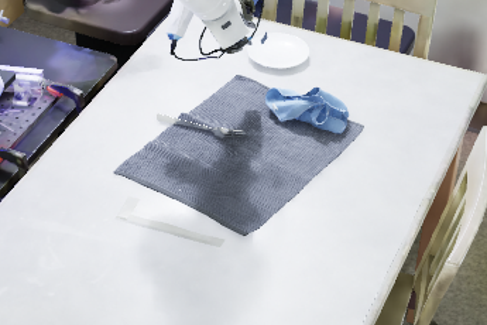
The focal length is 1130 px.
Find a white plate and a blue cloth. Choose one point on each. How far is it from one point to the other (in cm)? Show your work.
White plate: at (271, 57), depth ≈ 253.3 cm
Blue cloth: at (312, 109), depth ≈ 234.4 cm
Gap across the image ≈ 17.4 cm
Depth gap = 253.3 - 234.4 = 18.9 cm
Straight-line distance = sqrt(gap across the image^2 + depth gap^2) = sqrt(17.4^2 + 18.9^2) = 25.7 cm
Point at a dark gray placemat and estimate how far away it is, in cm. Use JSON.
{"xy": [236, 170], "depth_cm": 225.0}
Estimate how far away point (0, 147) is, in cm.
229.0
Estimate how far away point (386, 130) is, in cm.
236.5
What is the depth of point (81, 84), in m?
2.476
